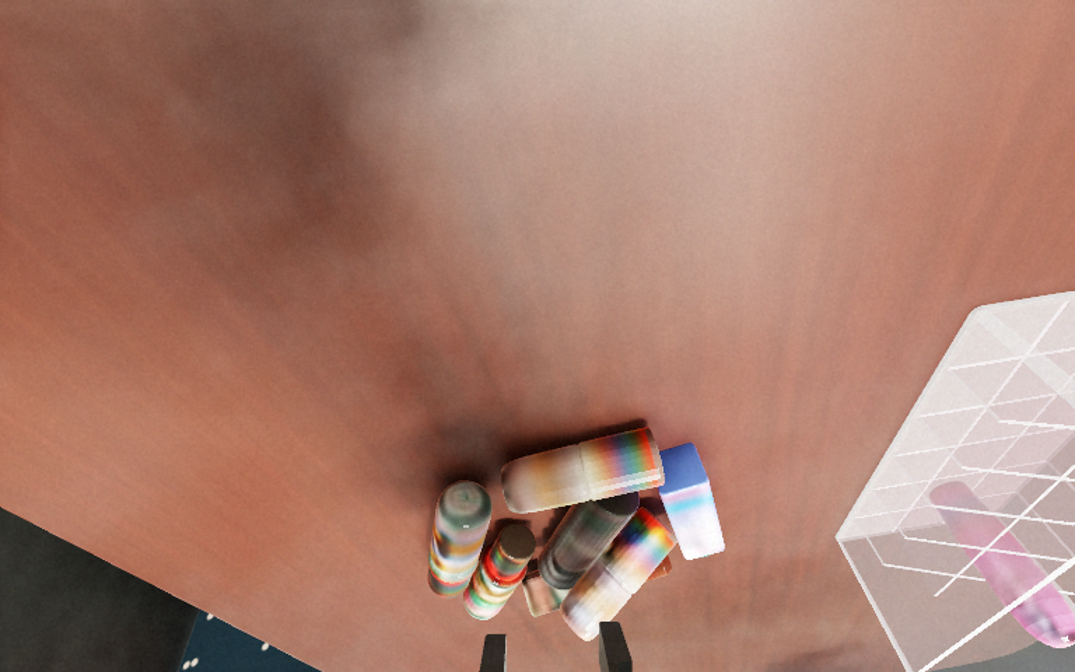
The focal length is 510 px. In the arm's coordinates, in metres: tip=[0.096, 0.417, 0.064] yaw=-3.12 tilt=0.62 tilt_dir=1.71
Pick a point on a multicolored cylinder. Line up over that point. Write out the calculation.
Multicolored cylinder: pixel (520, 542)
Where the gripper would land: (534, 492)
Error right in the image ~ -0.007 m
Error up in the image ~ -0.021 m
Image right, in the arm's axes = (cos(yaw), sin(yaw)) = (cos(-3.12), sin(-3.12)) = (-1.000, -0.022)
Image up, in the arm's axes = (-sin(yaw), cos(yaw)) = (0.022, -1.000)
Move = error right * image right + error up * image up = -0.007 * (-1.000, -0.022) + (-0.021) * (0.022, -1.000) = (0.007, 0.021) m
Goal = tip + move = (0.096, 0.417) + (0.007, 0.021) = (0.103, 0.438) m
Length of the move = sqrt(0.007**2 + 0.021**2) = 0.022 m
Lined up before moving (within 0.02 m)? 0.022 >= 0.02, so no
